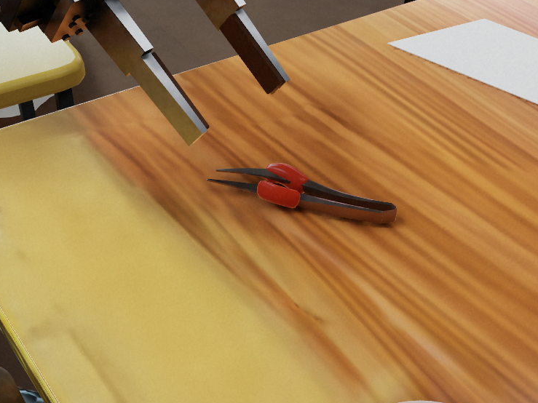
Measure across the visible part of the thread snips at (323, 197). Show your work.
Actual size ≈ 9.8 cm
Opposite edges: (233, 168), (393, 221)
Size in pixels = sqrt((393 - 233)^2 + (221 - 168)^2) = 169 px
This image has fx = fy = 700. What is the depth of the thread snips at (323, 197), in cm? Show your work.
Distance from the camera = focal length * actual size / size in pixels = 700 * 9.8 / 169 = 40.6 cm
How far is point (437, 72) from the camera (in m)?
0.530
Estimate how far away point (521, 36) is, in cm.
58.5
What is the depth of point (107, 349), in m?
0.313
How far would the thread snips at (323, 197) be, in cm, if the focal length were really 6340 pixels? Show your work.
Distance from the camera = focal length * actual size / size in pixels = 6340 * 9.8 / 169 = 367.6 cm
